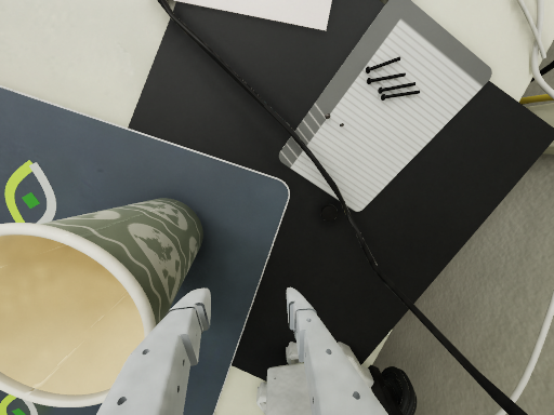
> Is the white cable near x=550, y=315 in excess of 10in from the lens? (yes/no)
no
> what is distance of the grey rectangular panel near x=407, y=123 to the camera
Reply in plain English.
That's 6.4in.
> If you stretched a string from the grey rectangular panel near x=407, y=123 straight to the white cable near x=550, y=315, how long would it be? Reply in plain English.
Approximately 6.1in.
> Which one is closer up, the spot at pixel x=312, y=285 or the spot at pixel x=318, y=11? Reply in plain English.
The spot at pixel x=318, y=11 is closer to the camera.
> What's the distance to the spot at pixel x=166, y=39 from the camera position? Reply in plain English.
The spot at pixel x=166, y=39 sits about 6.0in away.
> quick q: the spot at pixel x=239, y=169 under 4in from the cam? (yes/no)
no
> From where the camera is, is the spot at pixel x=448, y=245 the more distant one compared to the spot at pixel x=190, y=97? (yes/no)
yes
